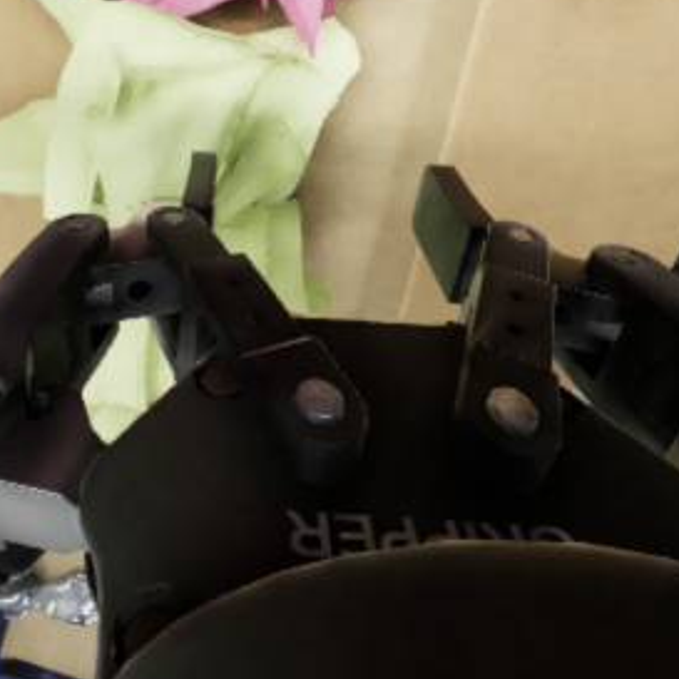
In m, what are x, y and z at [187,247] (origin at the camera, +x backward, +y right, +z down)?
(-0.109, -0.031, -0.020)

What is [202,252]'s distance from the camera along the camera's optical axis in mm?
109

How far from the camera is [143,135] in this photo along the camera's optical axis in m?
0.165

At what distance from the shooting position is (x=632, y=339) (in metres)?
0.127

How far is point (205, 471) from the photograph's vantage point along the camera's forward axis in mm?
78

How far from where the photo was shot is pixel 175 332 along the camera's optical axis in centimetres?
12.2

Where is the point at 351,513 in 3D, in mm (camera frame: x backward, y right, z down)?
(-79, -1, 18)

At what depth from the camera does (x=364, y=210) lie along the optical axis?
0.911 ft

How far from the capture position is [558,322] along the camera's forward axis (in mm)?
139

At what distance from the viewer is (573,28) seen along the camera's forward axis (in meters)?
0.234

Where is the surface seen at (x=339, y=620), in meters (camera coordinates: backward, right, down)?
(-0.046, -0.001, 0.017)

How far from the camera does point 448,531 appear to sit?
3.12 inches
